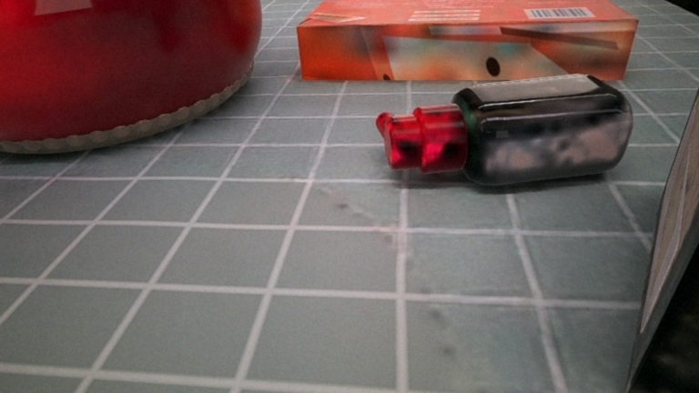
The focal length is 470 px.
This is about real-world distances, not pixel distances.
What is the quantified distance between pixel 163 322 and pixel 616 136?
7.85 inches

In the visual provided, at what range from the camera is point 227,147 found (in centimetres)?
27.6

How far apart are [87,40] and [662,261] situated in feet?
0.856

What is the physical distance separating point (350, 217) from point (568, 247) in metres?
0.090

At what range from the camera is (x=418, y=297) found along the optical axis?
6.59 inches

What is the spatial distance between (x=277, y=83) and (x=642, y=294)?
0.283 metres

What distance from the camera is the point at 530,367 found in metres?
0.141

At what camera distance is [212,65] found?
0.285 meters

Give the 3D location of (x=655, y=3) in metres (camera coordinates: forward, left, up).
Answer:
(0.495, -0.325, 0.205)

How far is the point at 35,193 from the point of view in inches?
9.68

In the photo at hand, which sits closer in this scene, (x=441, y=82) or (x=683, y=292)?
(x=683, y=292)

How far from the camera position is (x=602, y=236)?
0.619ft

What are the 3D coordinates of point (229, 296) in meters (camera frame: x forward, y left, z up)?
(0.174, 0.045, -0.037)

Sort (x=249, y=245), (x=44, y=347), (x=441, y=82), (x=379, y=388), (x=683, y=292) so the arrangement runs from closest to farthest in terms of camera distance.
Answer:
(x=683, y=292) < (x=379, y=388) < (x=44, y=347) < (x=249, y=245) < (x=441, y=82)

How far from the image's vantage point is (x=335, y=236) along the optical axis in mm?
199

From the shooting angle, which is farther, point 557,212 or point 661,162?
point 661,162

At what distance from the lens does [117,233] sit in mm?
211
